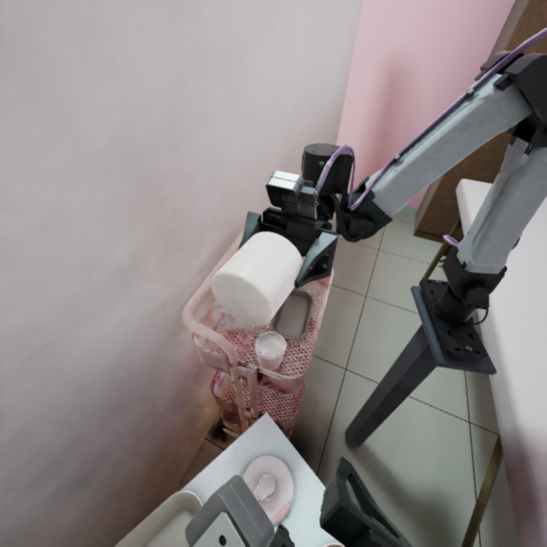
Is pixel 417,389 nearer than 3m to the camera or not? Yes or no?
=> yes
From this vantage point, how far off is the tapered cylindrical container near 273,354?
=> 0.604m
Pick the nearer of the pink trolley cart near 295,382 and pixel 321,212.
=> pixel 321,212
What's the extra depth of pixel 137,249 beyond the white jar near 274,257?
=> 0.190m
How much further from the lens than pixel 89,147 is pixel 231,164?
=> 0.325m
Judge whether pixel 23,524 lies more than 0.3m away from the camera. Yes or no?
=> yes
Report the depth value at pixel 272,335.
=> 0.640m
